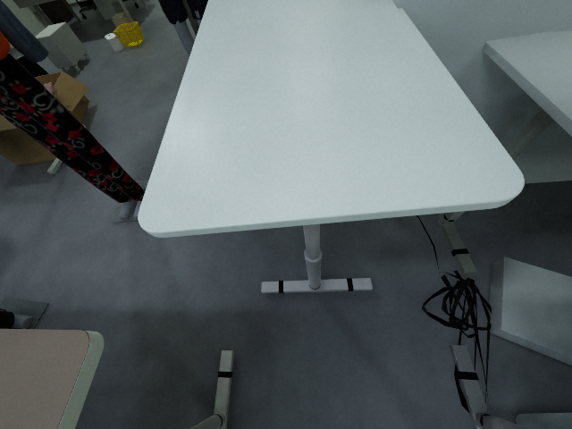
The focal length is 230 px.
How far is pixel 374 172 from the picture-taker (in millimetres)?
366

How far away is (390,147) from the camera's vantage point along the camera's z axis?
38.9 centimetres

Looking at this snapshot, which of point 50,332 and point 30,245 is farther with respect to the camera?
point 30,245

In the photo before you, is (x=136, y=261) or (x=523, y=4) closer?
(x=523, y=4)

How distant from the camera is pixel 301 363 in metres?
0.991

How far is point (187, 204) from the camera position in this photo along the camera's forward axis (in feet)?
1.241

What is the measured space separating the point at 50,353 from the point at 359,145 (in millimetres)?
532

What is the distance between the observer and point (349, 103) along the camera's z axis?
461 mm

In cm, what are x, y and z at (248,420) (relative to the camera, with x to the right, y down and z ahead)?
(-15.3, 82.4, 91.1)

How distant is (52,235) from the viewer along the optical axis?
1.525m

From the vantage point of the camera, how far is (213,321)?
1.118 meters

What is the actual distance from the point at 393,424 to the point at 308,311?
0.485 meters

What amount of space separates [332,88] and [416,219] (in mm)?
1030

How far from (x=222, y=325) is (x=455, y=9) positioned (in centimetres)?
143.1

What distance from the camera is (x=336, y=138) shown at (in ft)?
1.362

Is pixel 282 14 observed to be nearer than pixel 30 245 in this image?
Yes

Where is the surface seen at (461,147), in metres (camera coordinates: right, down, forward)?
(0.273, -0.105, 0.370)
